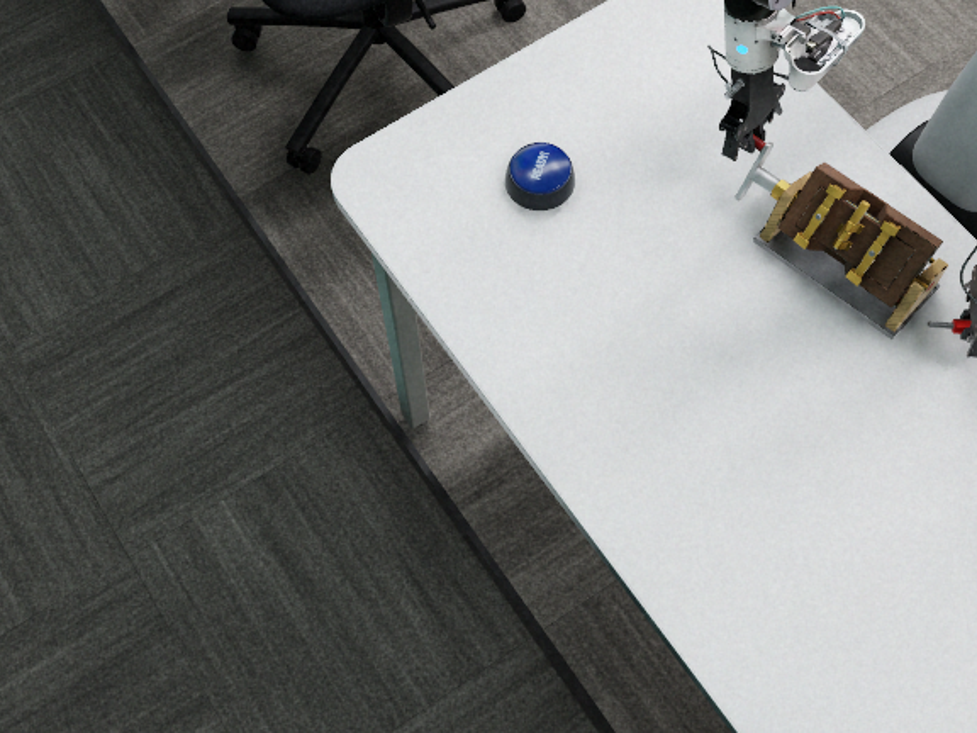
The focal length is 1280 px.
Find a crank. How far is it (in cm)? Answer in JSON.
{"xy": [759, 173], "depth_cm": 150.0}
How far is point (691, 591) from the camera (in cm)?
136.9
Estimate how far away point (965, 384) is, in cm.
145.1
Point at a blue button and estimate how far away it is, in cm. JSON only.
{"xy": [538, 180], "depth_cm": 156.3}
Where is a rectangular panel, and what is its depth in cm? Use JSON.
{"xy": [874, 251], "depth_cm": 143.3}
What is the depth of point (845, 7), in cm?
262.8
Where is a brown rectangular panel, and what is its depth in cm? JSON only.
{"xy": [831, 212], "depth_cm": 145.7}
